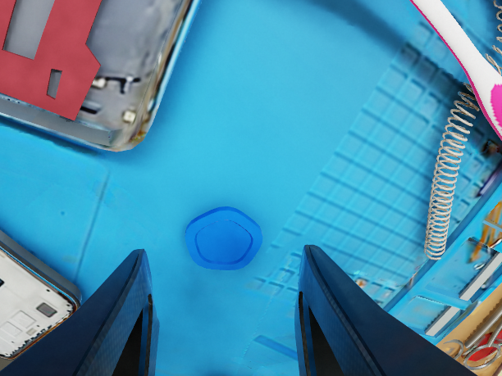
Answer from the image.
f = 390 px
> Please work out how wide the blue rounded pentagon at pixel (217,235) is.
2.6 centimetres
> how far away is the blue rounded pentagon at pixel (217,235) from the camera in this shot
12.9 centimetres
